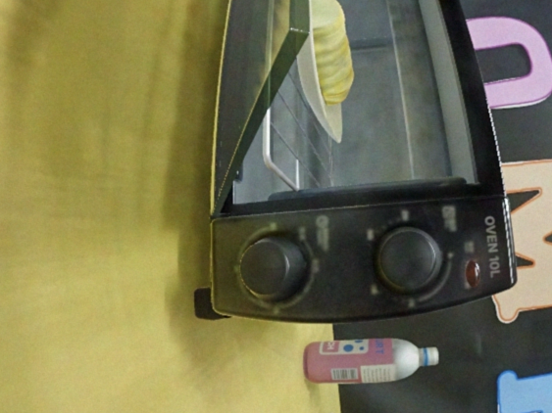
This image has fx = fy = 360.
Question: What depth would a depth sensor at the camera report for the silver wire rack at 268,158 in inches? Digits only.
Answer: 6.5

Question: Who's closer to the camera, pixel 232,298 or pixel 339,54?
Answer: pixel 232,298

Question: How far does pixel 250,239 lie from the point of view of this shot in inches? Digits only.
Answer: 8.2

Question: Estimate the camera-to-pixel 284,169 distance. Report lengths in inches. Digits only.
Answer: 12.8

